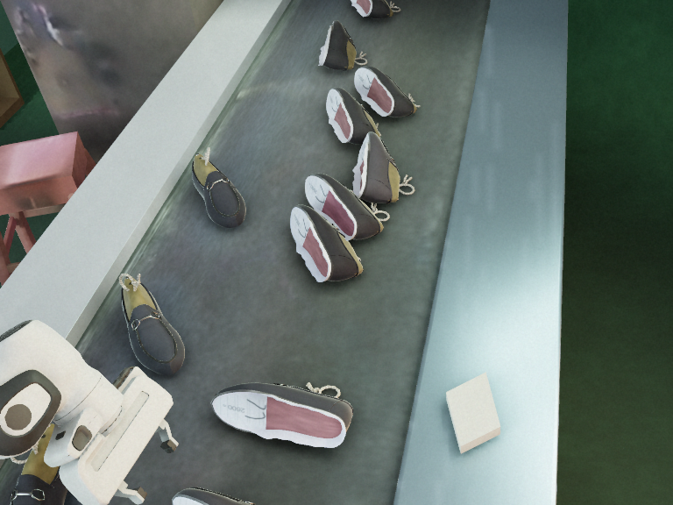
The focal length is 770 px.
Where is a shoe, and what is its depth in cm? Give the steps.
Pixel: (211, 184)
Edges: (204, 198), (230, 181)
Span in pixels = √((230 − 204)² + (198 − 181)²) = 31 px
Real span ≈ 7.1 cm
Depth = focal length × real span ÷ span in pixels = 770 × 7.1 ÷ 31 = 176.4 cm
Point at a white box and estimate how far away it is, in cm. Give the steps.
Pixel: (478, 401)
Edges: (451, 418), (494, 406)
Span in pixels = √((494 − 451)² + (418 − 406)²) = 45 px
Real span ≈ 7.1 cm
Depth = focal length × real span ÷ span in pixels = 770 × 7.1 ÷ 45 = 121.5 cm
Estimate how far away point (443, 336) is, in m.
1.352
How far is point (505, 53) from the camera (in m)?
2.094
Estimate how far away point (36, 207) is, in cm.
230.4
